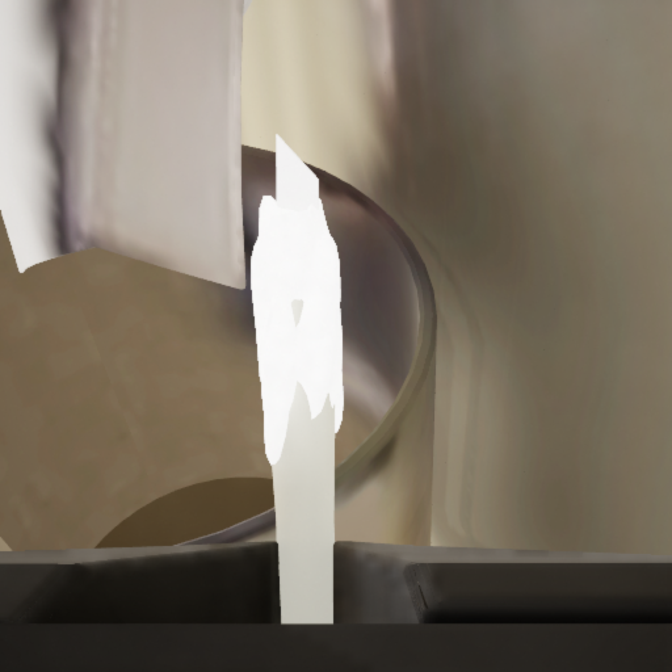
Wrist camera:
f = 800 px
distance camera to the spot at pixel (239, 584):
69 mm
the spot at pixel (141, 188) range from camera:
117 mm
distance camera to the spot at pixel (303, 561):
98 mm
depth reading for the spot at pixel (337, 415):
94 mm
